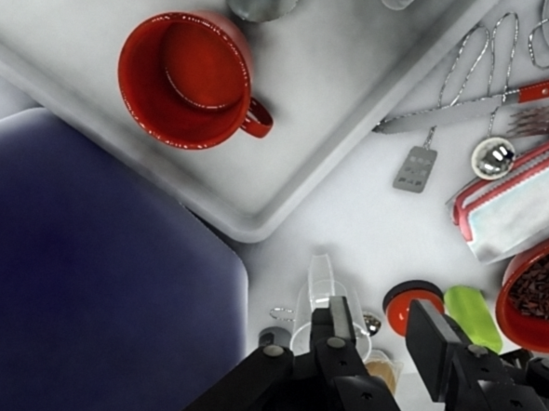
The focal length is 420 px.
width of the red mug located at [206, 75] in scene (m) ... 0.101
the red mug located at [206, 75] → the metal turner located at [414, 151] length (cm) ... 20.0
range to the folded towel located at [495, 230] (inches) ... 16.0
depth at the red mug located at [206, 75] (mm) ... 360
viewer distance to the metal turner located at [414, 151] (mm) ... 395
